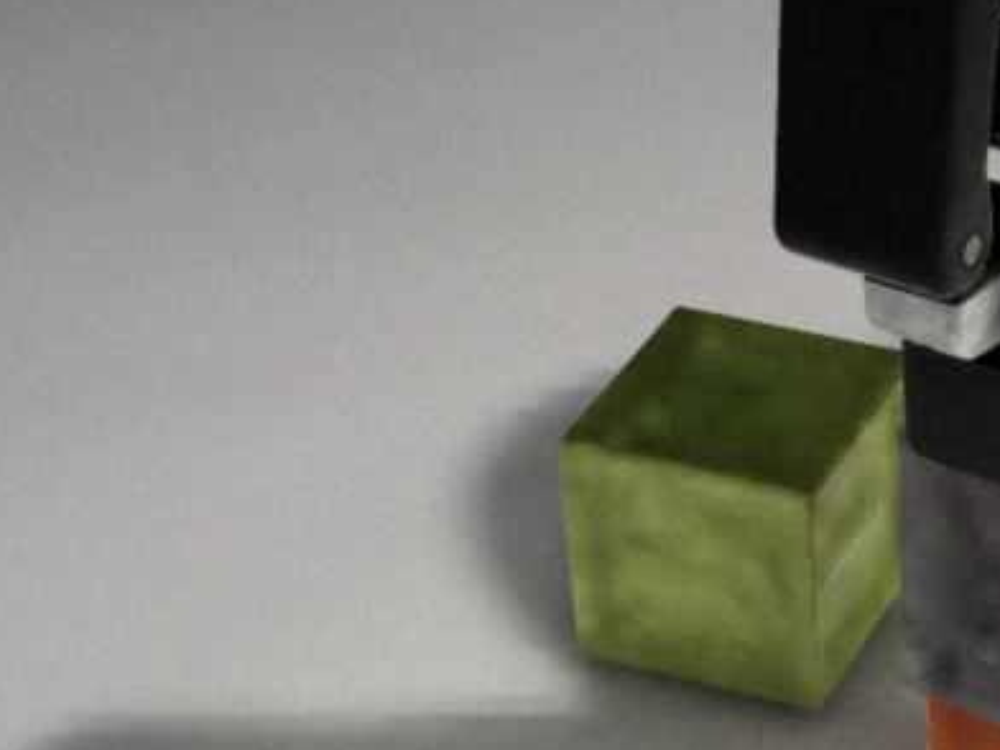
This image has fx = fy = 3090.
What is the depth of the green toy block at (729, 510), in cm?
63.0
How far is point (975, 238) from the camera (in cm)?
40.5
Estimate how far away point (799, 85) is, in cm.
40.1
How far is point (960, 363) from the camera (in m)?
0.443
